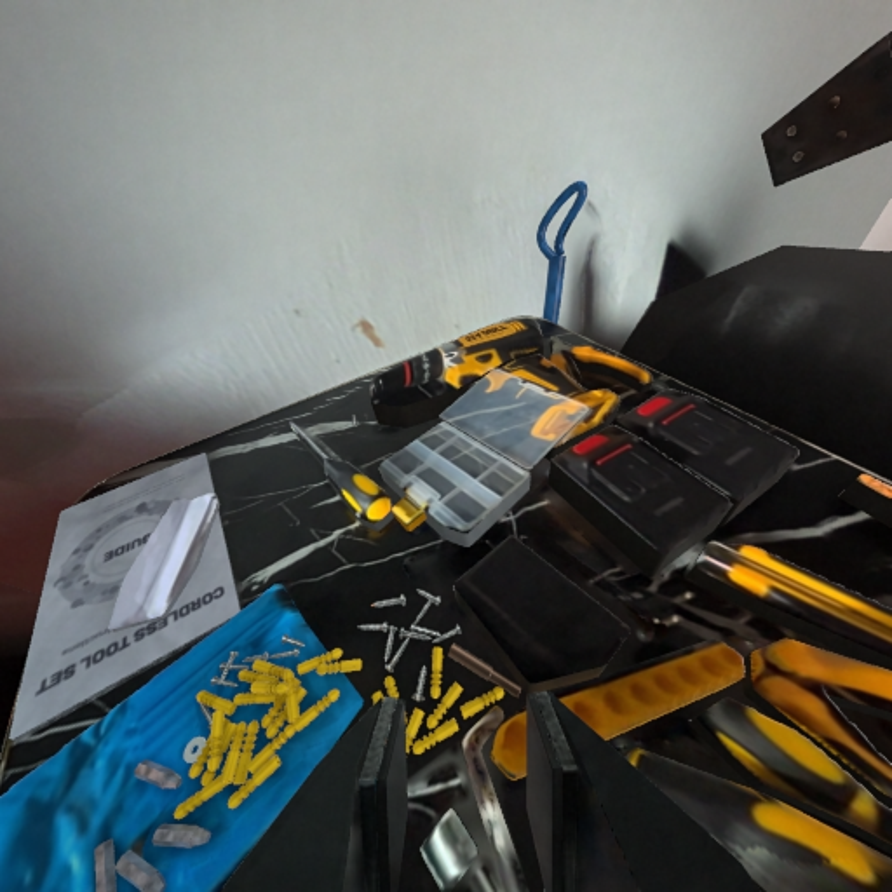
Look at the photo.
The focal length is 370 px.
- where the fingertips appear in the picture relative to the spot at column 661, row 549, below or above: below
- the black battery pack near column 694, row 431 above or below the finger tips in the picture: above
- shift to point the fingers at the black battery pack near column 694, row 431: right by 16.7cm, up by 8.2cm
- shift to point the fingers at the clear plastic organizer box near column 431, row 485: left by 1.6cm, up by 4.3cm
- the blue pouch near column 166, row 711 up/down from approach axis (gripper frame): down by 6.8cm
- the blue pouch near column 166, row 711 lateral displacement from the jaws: left by 15.1cm
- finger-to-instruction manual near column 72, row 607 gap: 30.5cm
